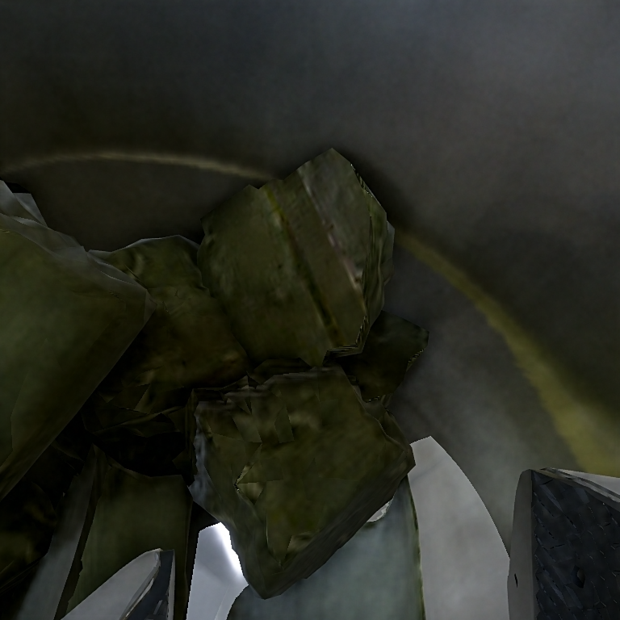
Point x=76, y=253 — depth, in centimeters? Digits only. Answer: 6
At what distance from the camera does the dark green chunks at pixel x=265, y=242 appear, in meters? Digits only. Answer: 0.09
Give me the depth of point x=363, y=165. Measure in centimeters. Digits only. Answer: 8
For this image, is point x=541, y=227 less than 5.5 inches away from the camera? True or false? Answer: true
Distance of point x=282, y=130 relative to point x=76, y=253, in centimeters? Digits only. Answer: 5
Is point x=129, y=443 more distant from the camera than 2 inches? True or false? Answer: true
